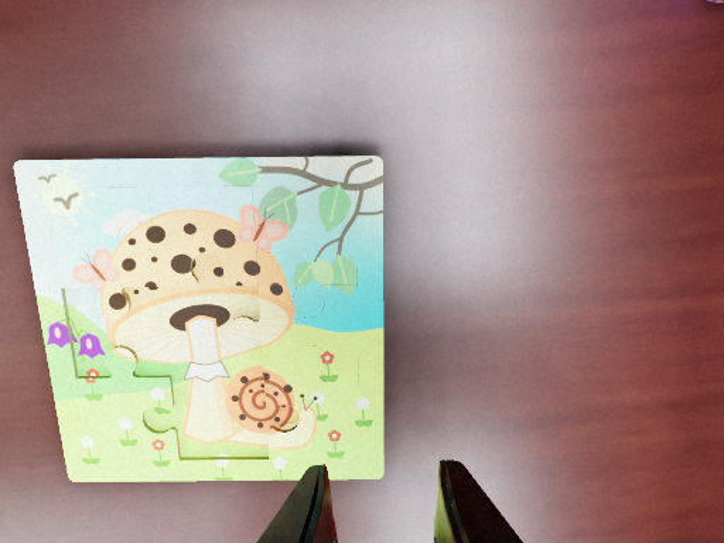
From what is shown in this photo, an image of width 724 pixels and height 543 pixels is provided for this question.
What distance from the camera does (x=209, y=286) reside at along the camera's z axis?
0.707 feet

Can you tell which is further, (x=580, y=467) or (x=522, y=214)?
(x=580, y=467)

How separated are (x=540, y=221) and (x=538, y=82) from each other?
54 millimetres

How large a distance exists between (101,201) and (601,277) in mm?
207

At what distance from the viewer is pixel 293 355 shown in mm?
220

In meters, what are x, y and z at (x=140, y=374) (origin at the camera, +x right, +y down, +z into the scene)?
(-0.097, 0.045, 0.225)

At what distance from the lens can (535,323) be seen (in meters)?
0.222

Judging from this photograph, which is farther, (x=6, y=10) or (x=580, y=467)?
(x=580, y=467)

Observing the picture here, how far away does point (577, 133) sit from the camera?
203 millimetres

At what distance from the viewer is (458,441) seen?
0.237 meters

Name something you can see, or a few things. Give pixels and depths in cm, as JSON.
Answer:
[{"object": "mushroom puzzle board", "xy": [226, 427], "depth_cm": 23.2}]

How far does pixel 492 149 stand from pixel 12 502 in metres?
0.273

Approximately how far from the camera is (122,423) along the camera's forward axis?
22.8cm

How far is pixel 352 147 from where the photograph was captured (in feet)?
0.671

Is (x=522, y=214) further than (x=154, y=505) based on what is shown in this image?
No

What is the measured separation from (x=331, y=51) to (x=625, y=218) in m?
0.136

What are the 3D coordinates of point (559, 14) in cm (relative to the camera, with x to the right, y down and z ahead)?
(7.4, -9.6, 19.2)

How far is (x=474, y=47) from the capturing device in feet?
0.640
